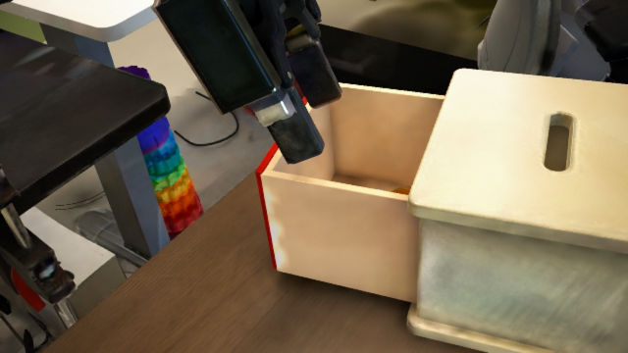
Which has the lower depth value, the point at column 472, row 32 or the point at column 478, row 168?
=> point at column 478, row 168
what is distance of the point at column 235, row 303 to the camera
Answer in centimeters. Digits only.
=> 42.1
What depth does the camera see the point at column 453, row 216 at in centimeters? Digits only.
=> 31.6
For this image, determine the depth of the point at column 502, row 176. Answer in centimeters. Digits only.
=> 33.3
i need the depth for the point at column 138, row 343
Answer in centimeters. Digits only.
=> 40.1
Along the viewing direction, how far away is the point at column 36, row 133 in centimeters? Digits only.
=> 50.3
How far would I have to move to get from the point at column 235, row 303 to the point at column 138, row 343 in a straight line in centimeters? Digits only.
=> 6.8
